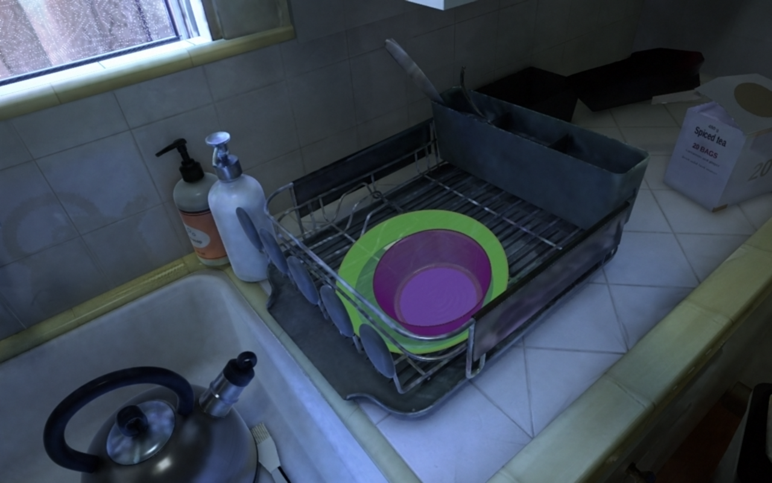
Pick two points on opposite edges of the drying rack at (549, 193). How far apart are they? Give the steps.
Real span ~ 43.7 cm
Edges: (294, 342), (562, 120)
Apparent span = sqrt((562 - 294)**2 + (342 - 120)**2) = 348 px
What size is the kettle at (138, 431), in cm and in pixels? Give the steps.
Real span ~ 5.8 cm
Edges: (114, 423), (167, 442)
Apparent span = sqrt((167 - 114)**2 + (442 - 423)**2) = 56 px
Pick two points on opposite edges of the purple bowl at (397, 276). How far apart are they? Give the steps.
Real span ~ 11.8 cm
Edges: (393, 319), (473, 239)
Apparent span = sqrt((473 - 393)**2 + (319 - 239)**2) = 113 px
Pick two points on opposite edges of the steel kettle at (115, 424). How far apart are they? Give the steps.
Real span ~ 21.5 cm
Edges: (45, 424), (246, 424)
Apparent span = 246 - 45 = 201 px
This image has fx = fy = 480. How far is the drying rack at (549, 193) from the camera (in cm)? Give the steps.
Depth = focal length * real span / apparent span = 480 * 43.7 / 348 = 60.3 cm
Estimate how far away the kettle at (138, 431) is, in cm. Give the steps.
Depth = focal length * real span / apparent span = 480 * 5.8 / 56 = 49.7 cm
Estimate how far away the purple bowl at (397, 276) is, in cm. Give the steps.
Depth = focal length * real span / apparent span = 480 * 11.8 / 113 = 50.1 cm
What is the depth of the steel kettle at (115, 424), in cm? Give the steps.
Depth = focal length * real span / apparent span = 480 * 21.5 / 201 = 51.3 cm
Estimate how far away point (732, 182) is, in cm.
67.6
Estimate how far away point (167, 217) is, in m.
0.669
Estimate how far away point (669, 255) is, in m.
0.643
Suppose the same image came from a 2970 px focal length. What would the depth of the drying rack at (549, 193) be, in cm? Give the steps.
Depth = focal length * real span / apparent span = 2970 * 43.7 / 348 = 373.0 cm
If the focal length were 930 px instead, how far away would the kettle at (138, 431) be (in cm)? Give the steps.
Depth = focal length * real span / apparent span = 930 * 5.8 / 56 = 96.3 cm
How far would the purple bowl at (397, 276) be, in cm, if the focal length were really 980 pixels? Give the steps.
Depth = focal length * real span / apparent span = 980 * 11.8 / 113 = 102.3 cm
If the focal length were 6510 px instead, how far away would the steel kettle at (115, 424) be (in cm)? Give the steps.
Depth = focal length * real span / apparent span = 6510 * 21.5 / 201 = 696.3 cm
